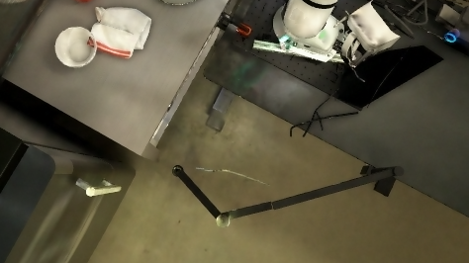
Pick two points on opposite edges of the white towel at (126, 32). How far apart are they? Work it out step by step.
Actual size ≈ 17.8 cm
Endpoints: (93, 26), (147, 36)
Size in the image = √((147 - 93)² + (36 - 26)²) = 55 px
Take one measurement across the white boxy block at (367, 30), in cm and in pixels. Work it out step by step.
Actual size ≈ 14.0 cm
Endpoints: (342, 46), (384, 21)
Size in the image = √((384 - 342)² + (46 - 21)²) = 49 px
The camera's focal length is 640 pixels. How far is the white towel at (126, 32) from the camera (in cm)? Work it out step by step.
Depth = focal length × actual size / size in the image = 640 × 17.8 / 55 = 207.1 cm
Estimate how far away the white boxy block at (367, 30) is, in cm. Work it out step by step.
Depth = focal length × actual size / size in the image = 640 × 14.0 / 49 = 182.9 cm
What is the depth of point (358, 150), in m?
1.975
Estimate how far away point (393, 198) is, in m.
2.885
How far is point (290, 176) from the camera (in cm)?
290.1
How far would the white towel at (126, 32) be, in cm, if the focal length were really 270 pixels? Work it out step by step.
Depth = focal length × actual size / size in the image = 270 × 17.8 / 55 = 87.4 cm
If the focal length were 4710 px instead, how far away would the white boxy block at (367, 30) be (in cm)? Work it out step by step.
Depth = focal length × actual size / size in the image = 4710 × 14.0 / 49 = 1345.7 cm
